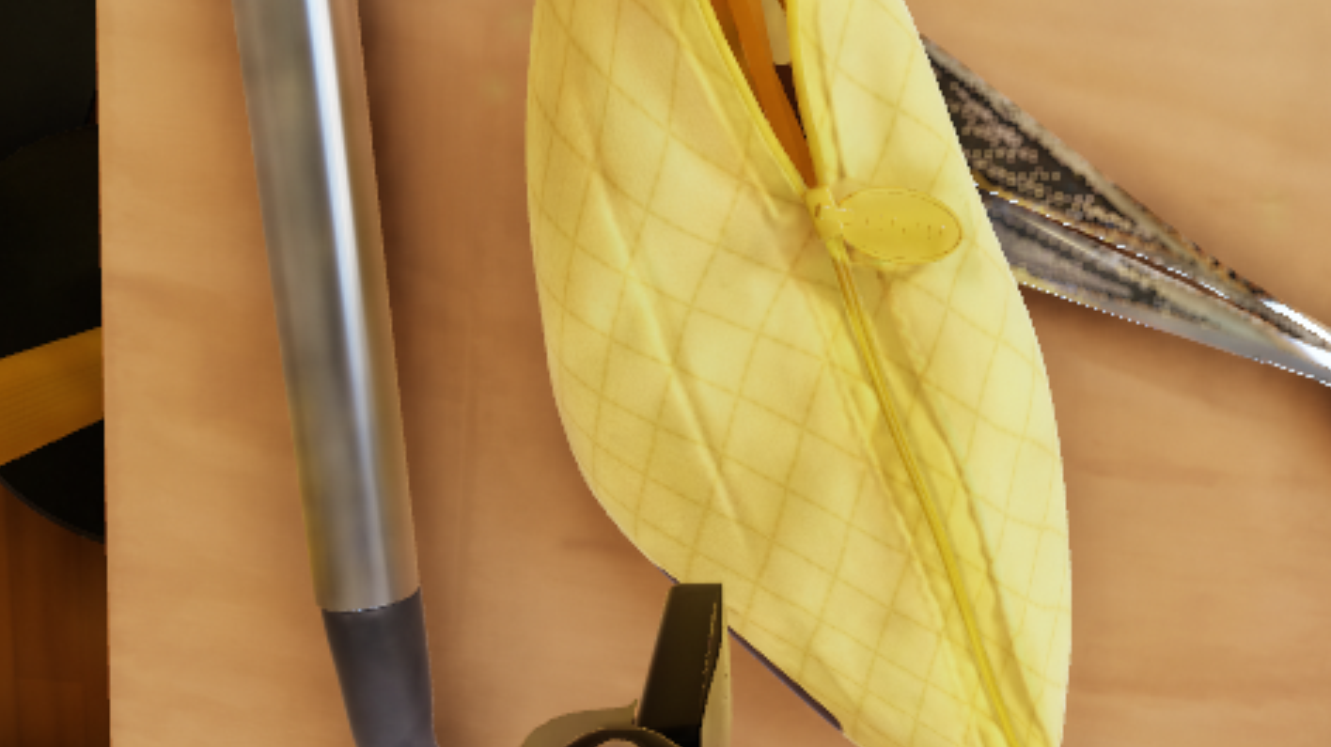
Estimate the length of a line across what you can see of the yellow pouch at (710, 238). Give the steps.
Physical span ~ 7.6 cm
Endpoints: (539, 295), (961, 155)
Span in pixels = sqrt((961 - 539)**2 + (295 - 155)**2) = 445 px
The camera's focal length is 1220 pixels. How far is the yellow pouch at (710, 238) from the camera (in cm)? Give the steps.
Distance = focal length * physical span / span in pixels = 1220 * 7.6 / 445 = 20.8 cm
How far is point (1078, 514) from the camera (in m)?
0.273
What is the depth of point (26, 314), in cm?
93.6
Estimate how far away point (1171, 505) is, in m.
0.273
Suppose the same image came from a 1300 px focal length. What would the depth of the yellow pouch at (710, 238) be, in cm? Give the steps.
Distance = focal length * physical span / span in pixels = 1300 * 7.6 / 445 = 22.2 cm
